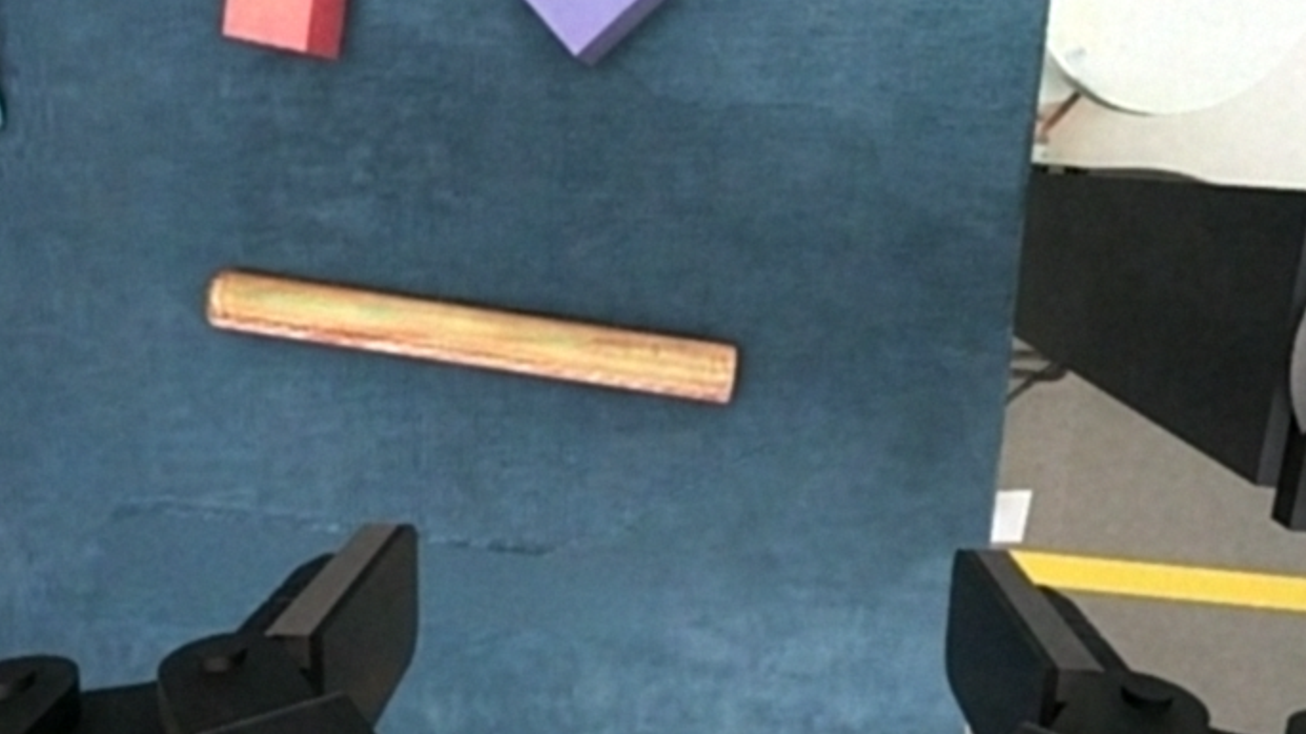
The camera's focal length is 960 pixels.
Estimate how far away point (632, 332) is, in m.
0.436
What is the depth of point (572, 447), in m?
0.462
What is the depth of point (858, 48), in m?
0.425
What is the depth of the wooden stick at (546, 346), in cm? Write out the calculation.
Physical size ≈ 23.7 cm
Edges: (206, 295), (733, 374)
Size in the image = sqrt((733 - 206)^2 + (374 - 295)^2) = 533 px
Depth = focal length * physical size / size in the image = 960 * 23.7 / 533 = 42.7 cm
